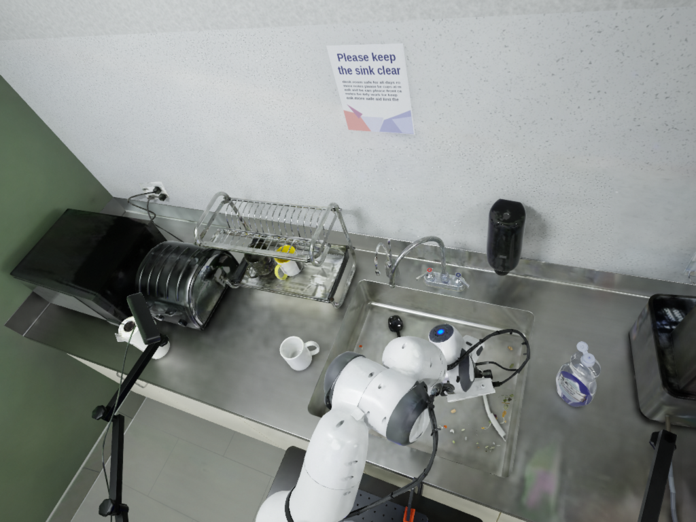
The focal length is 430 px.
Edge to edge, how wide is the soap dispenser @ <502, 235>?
~0.3 ft.
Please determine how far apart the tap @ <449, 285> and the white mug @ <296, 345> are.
~1.9 ft.
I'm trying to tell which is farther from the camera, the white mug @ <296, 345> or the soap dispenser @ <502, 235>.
The white mug.
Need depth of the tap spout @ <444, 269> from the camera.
~5.0 ft.
